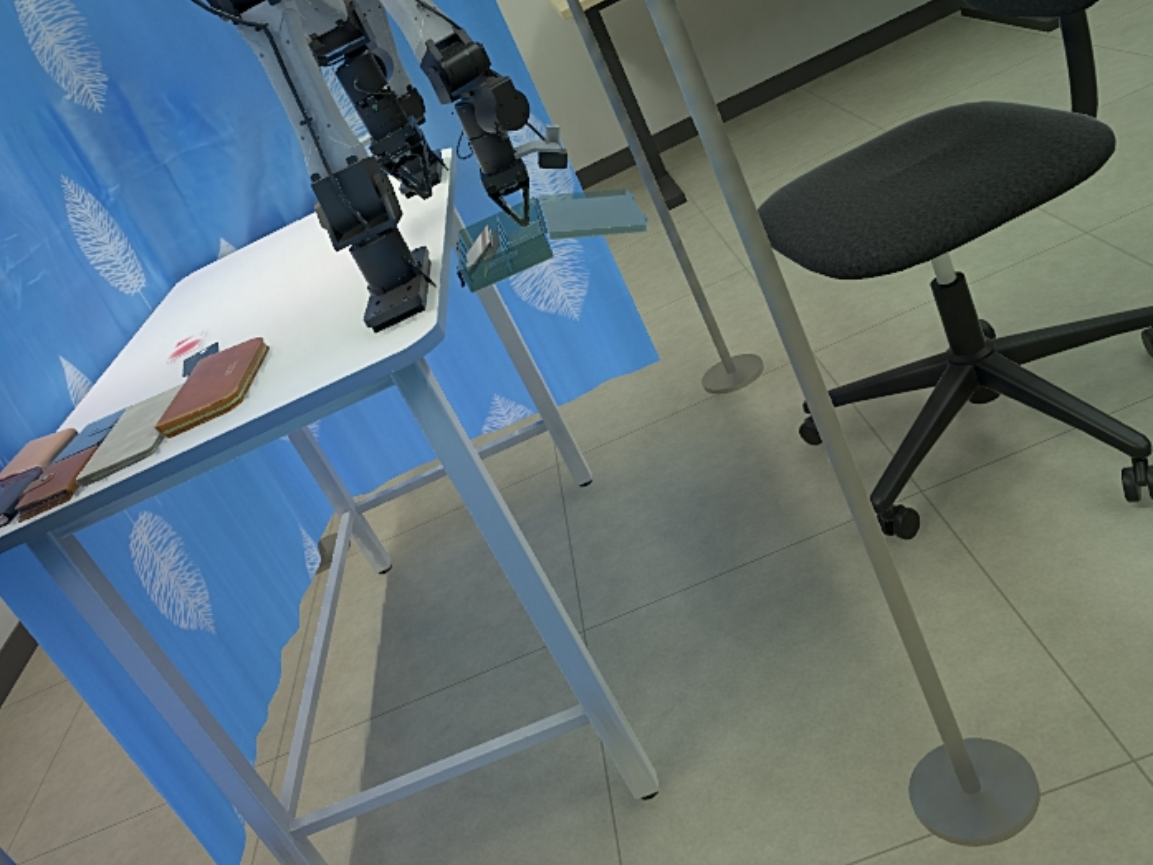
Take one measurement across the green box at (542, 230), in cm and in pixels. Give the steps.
True size ≈ 28.3 cm
Edges: (458, 261), (633, 198)
Apparent size = √((633 − 458)² + (261 − 198)²) = 186 px
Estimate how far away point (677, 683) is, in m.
1.583
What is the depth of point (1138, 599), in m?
1.339
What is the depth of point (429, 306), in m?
1.167
